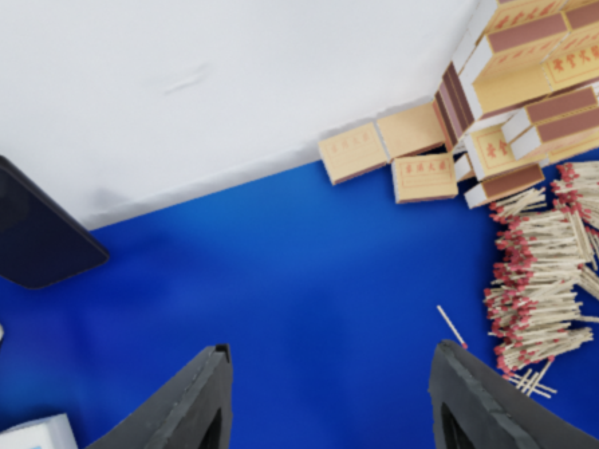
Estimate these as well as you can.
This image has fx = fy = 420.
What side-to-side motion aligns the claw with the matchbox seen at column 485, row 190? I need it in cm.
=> The lateral shift required before the jaws line up with the matchbox seen at column 485, row 190 is 12.9 cm right.
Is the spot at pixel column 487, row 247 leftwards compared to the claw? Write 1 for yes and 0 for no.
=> 0
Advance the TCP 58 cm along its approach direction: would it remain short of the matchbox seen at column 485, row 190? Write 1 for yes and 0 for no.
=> 0
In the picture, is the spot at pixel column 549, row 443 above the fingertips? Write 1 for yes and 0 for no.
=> 0.
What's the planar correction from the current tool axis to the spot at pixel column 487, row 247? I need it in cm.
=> The alignment correction needed for the spot at pixel column 487, row 247 in the end effector's frame is 14.4 cm right and 11.0 cm down.
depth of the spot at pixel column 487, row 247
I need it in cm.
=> The scene depth at the spot at pixel column 487, row 247 is 36.4 cm.
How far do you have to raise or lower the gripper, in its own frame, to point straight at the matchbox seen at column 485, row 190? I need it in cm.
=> The gripper's vertical error to the matchbox seen at column 485, row 190, expressed in its own frame, is 5.6 cm down.
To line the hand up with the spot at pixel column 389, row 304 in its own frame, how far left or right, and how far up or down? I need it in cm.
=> The sideways and vertical offset from the gripper's axis to the spot at pixel column 389, row 304 is 5.9 cm right and 14.9 cm down.
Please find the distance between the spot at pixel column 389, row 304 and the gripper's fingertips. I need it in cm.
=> The gap from the gripper tips to the spot at pixel column 389, row 304 is around 26.6 cm.
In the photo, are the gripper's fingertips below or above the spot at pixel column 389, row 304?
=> The gripper's fingertips appear below the spot at pixel column 389, row 304 in the photo.
